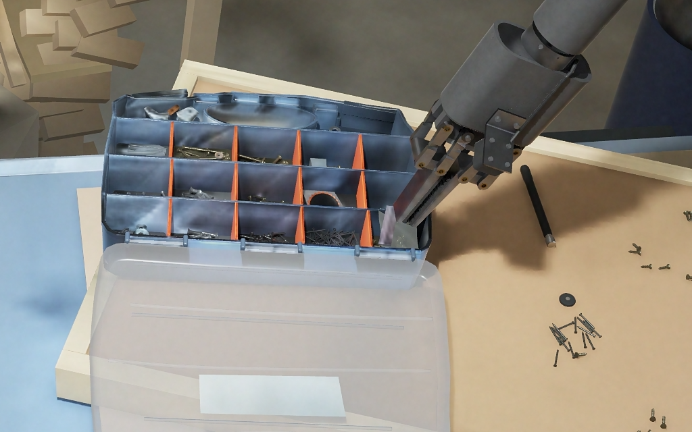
the black rod seen at (x=530, y=184) distance from lens = 1.40 m.
estimated depth of point (x=311, y=152) = 1.37 m.
point (x=565, y=230) distance to camera = 1.38 m.
d(point (x=565, y=230), the black rod seen at (x=530, y=184)) = 0.06 m.
viewer distance to point (x=338, y=184) = 1.33 m.
distance camera to point (x=390, y=198) = 1.35 m.
point (x=198, y=108) to point (x=476, y=142) depth separation = 0.25 m.
